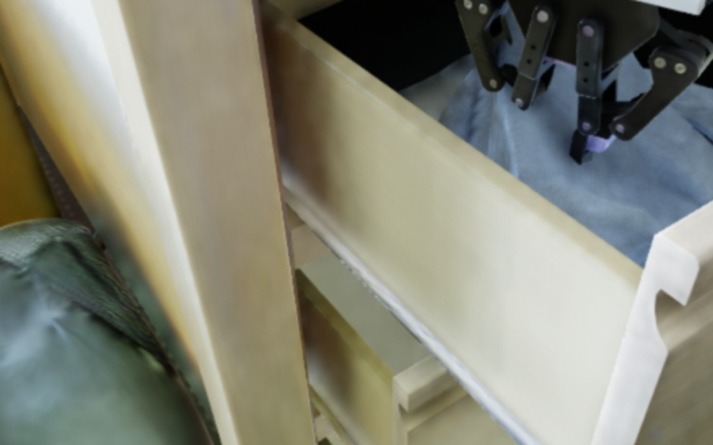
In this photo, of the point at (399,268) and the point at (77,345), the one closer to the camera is the point at (399,268).
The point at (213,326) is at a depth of 481 mm.
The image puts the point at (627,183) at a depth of 457 mm.
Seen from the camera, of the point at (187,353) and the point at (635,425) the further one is the point at (187,353).
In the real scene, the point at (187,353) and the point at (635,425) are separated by 493 mm, point to point.
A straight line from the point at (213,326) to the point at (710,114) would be 362 mm long.
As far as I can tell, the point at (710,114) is 511 mm from the camera.
